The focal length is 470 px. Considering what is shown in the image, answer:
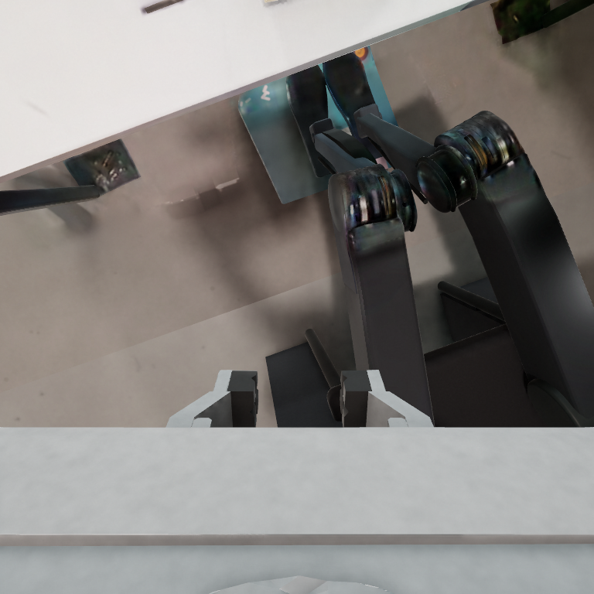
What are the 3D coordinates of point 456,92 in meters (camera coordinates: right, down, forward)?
(0.395, -0.506, 1.160)

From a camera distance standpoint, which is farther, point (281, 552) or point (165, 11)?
point (165, 11)

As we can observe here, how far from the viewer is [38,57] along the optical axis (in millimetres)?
384

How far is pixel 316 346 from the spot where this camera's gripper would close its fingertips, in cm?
91.7

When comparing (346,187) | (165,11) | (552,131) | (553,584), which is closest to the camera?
(553,584)

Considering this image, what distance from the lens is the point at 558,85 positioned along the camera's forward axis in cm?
118.8

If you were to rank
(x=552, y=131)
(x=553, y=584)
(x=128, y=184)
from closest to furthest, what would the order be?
(x=553, y=584) → (x=128, y=184) → (x=552, y=131)

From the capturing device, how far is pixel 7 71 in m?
0.38

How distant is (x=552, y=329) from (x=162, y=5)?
2.113ft

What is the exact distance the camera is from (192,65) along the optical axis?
400mm

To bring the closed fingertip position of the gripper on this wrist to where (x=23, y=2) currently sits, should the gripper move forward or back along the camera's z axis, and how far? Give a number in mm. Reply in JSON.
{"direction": "forward", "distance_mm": 187}

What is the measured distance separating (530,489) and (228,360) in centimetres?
115.3

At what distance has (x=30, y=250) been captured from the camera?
3.658 ft

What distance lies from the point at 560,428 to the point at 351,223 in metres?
0.54

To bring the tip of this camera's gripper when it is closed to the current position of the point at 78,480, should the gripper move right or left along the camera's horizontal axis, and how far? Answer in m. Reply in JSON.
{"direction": "left", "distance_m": 0.054}

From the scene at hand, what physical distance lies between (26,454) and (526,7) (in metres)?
1.41

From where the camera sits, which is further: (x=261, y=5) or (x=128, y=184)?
(x=128, y=184)

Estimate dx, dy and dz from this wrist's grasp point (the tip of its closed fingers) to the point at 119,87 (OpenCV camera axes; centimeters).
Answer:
(-15.1, -21.2, 20.9)

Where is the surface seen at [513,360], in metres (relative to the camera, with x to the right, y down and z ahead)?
(0.384, 0.113, 0.831)

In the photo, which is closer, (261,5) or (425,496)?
(425,496)

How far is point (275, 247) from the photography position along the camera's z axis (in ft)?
3.89

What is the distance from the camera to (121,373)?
1.21m

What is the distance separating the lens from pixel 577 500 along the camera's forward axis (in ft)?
0.36

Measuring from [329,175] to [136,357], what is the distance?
666mm

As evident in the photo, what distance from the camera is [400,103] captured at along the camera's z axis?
3.768ft

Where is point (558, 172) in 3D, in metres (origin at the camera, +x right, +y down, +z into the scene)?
(0.689, -0.328, 1.237)

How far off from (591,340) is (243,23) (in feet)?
2.12
